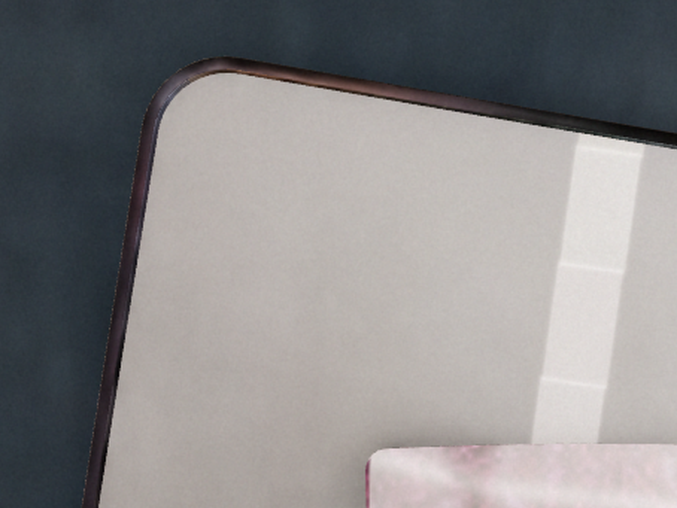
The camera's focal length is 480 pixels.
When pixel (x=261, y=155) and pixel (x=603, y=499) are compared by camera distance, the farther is pixel (x=261, y=155).
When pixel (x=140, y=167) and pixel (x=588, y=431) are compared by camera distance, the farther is pixel (x=140, y=167).
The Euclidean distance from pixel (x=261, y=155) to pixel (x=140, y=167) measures 21 mm.
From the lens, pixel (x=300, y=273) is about 94 mm away.
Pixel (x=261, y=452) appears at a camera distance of 89 mm.
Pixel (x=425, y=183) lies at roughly 90 mm from the camera.
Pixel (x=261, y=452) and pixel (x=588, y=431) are 58 mm apart.
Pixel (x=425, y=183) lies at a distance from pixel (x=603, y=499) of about 64 mm.
